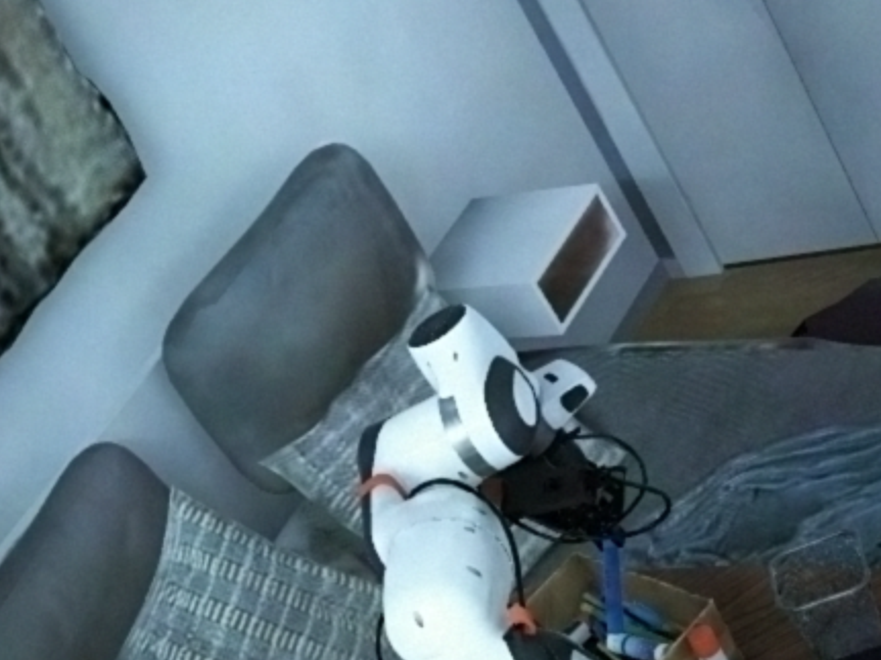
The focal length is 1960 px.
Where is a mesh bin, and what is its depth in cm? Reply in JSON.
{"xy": [869, 630], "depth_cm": 210.3}
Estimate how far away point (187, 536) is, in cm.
289.9
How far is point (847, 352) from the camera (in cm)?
328.5
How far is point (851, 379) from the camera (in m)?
3.188
